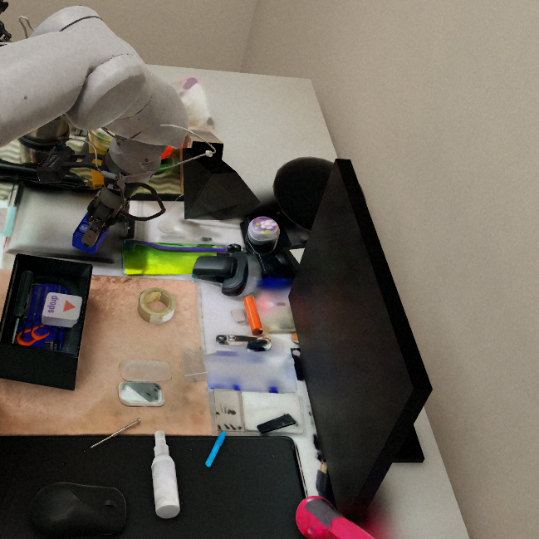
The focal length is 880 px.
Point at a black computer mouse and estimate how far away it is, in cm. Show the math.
Location: (83, 502)
Edges: (29, 509), (126, 509)
Size in pixels = 126 - 29 = 97 px
Actual size ~ 11.8 cm
Depth = focal length * actual size / size in pixels = 880 * 11.8 / 97 = 107.1 cm
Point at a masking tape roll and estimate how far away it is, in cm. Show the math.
Location: (155, 315)
Edges: (138, 302), (174, 309)
Size in pixels = sqrt((174 - 138)**2 + (309 - 302)**2) = 37 px
Actual size ~ 5.6 cm
Depth = focal length * actual size / size in pixels = 880 * 5.6 / 37 = 133.2 cm
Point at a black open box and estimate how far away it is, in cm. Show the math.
Location: (79, 283)
Edges: (32, 383), (51, 258)
Size in pixels = sqrt((51 - 32)**2 + (383 - 258)**2) = 126 px
Actual size ~ 18.7 cm
Depth = focal length * actual size / size in pixels = 880 * 18.7 / 126 = 130.6 cm
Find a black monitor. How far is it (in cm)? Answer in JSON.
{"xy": [360, 326], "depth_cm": 110.8}
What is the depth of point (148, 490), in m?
1.138
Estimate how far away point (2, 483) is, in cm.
111.2
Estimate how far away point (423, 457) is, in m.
1.238
